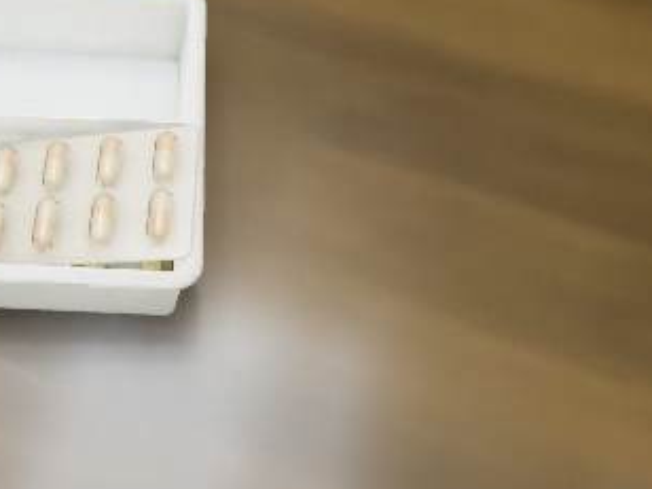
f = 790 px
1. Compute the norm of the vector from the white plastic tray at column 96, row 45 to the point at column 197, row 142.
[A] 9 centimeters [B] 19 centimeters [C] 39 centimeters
A
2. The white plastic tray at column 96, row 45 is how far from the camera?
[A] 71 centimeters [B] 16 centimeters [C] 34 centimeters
C
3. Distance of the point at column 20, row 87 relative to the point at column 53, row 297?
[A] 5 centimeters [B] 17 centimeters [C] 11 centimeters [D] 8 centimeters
C
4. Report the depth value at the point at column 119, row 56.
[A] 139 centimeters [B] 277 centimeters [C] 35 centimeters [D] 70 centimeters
C
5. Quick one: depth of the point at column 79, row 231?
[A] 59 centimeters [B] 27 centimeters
B
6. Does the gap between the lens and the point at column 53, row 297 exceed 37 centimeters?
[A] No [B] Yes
A
